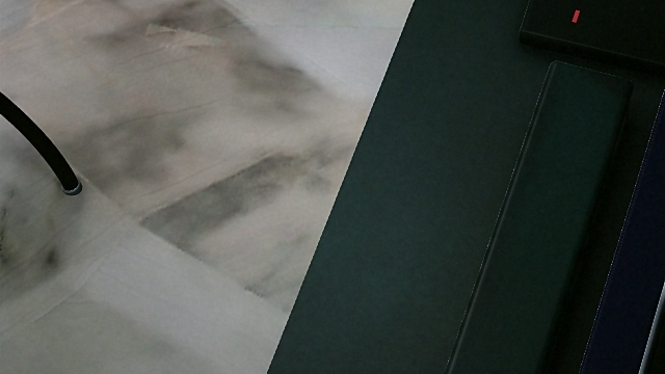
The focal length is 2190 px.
From the camera, how far is pixel [574, 172] in m? Digits only.
=> 2.07
Depth estimate for pixel [415, 29], please. I need it in m. Digits only.
=> 2.23
Say how far pixel [558, 331] is from pixel [401, 56]. I need it in m. Digits only.
=> 0.37
I'd like the distance from the camera to pixel [558, 331]. I need it in m. Digits only.
=> 1.99
How far away from the viewer does pixel [452, 63] sit in m? Digits only.
=> 2.21
